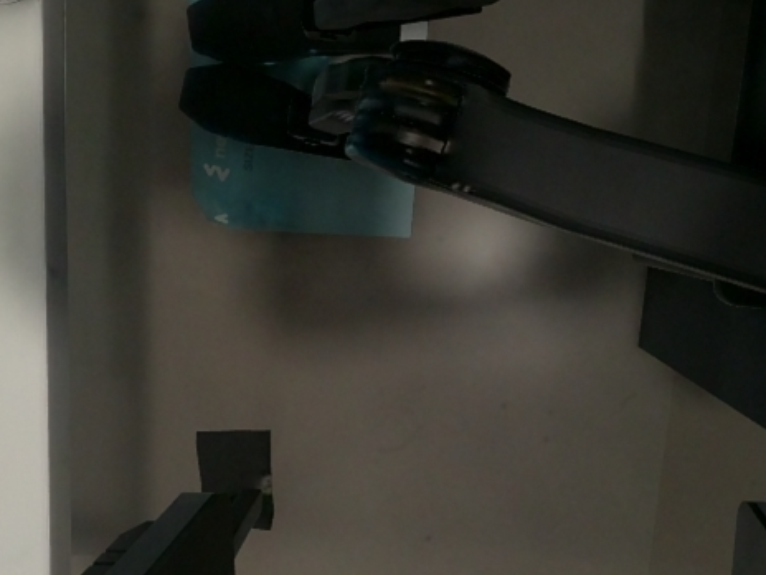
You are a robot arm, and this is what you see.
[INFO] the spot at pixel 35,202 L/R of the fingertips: left
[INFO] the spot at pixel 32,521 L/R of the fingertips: left
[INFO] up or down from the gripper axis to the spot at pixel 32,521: down
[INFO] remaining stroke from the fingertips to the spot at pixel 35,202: 28.0 centimetres
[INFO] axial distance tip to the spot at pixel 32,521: 26.8 centimetres
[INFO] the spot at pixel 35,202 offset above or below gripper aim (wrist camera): up by 4.3 centimetres
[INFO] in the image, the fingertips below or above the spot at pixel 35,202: below
